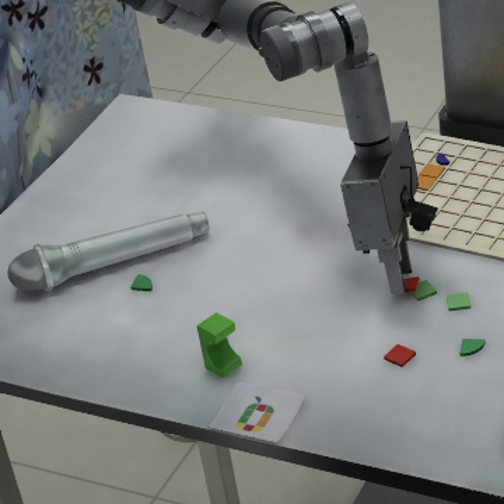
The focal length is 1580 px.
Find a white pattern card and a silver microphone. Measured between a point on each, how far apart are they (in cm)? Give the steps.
White pattern card: pixel (280, 408), depth: about 166.9 cm
Silver microphone: pixel (55, 259), depth: about 184.2 cm
Offset in the image plane: about 32.1 cm
Depth offset = 184.2 - 166.9 = 17.3 cm
Distance = sqrt(offset in the image plane^2 + depth offset^2) = sqrt(32.1^2 + 17.3^2) = 36.5 cm
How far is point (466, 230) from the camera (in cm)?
189.9
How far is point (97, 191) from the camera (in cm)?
203.4
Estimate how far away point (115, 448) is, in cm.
273.2
